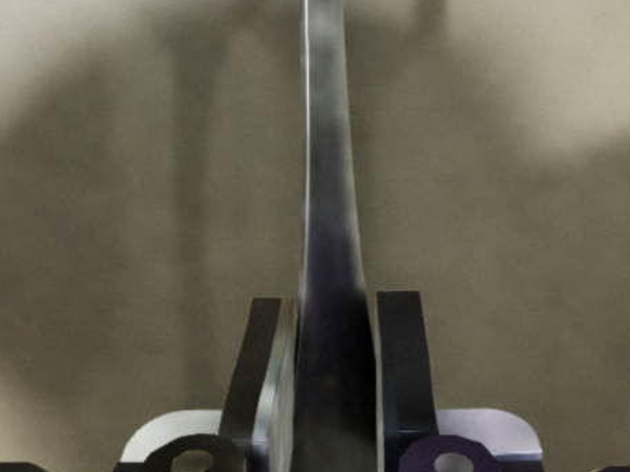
the point at 393,365 camera distance (millimeters):
135
the point at 137,319 camera range (millimeters):
210
the point at 77,43 camera depth (millimeters):
190
